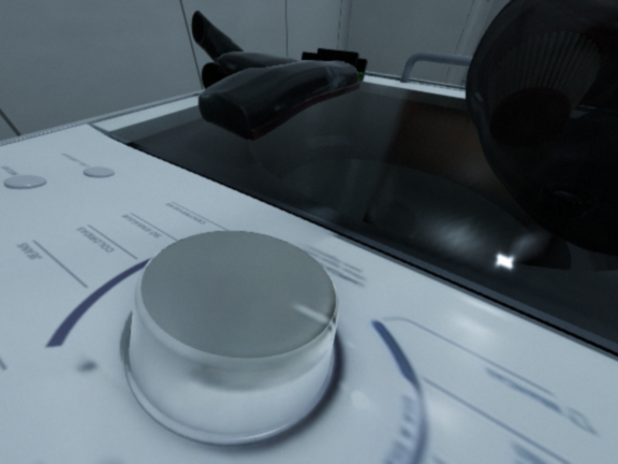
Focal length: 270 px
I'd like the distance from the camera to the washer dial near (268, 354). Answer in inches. 2.1
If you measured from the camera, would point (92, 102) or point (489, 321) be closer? point (489, 321)
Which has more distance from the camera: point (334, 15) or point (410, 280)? point (334, 15)
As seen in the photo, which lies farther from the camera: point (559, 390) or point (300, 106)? point (300, 106)
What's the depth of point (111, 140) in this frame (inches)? 8.5
